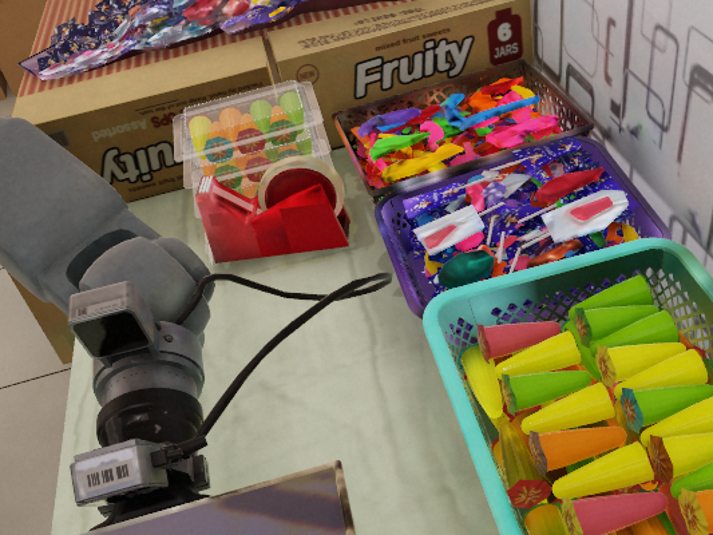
Between the turquoise basket at pixel column 471, row 424 and the cardboard box at pixel column 143, row 59, the one closer to the camera is the turquoise basket.
Comparing how far the brown basket at pixel column 468, row 79 and the yellow cone at pixel column 709, row 417 are from the camera, the farther is the brown basket.
In this image, the depth of the spot at pixel column 555, row 282 is roughly 0.71 meters.
